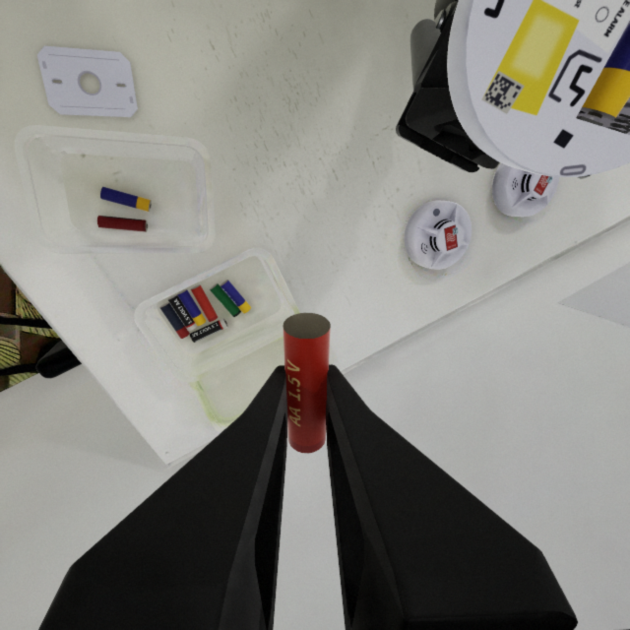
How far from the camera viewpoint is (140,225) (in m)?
0.391

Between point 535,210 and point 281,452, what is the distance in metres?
0.571

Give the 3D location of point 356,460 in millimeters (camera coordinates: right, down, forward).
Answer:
(7, 25, 60)

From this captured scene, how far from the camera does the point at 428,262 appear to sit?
0.493 m

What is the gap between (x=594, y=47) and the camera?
11.6 cm

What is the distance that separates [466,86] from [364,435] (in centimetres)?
12.8

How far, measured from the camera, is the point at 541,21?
4.47 inches

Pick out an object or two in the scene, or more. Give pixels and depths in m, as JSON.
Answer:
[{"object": "clear plastic box", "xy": [178, 215], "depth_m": 0.411}, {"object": "white smoke detector", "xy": [445, 239], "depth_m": 0.470}, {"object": "red battery", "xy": [310, 379], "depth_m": 0.100}, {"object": "white cover plate", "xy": [91, 61], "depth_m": 0.344}]

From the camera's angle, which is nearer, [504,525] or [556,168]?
[504,525]

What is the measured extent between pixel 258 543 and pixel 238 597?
0.045 metres

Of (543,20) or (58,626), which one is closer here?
(58,626)

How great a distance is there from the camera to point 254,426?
2.81 inches

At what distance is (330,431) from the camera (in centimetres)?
10.1

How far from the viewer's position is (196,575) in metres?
0.039

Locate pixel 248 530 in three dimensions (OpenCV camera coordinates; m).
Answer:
(-0.010, 0.031, 0.049)

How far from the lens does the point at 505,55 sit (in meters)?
0.118

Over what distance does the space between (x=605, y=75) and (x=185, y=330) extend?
0.435 meters

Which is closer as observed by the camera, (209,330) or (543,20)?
(543,20)
